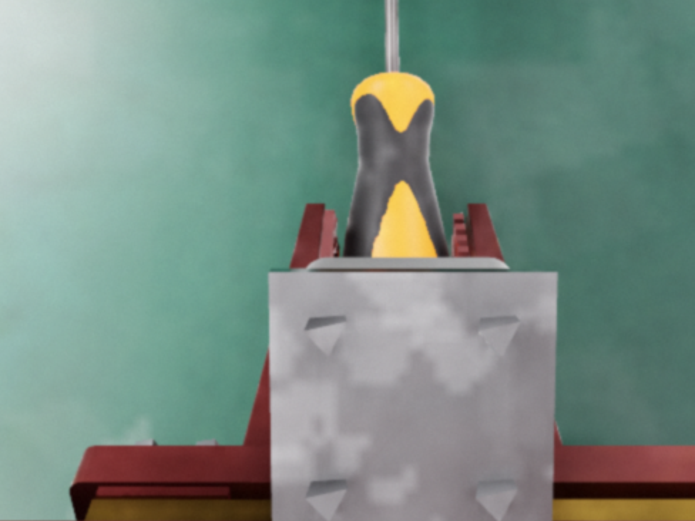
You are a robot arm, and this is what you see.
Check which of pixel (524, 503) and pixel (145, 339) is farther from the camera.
pixel (145, 339)
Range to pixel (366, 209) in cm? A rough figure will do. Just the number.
18
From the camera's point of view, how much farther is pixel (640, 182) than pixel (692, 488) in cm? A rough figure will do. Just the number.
12
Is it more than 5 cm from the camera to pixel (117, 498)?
yes
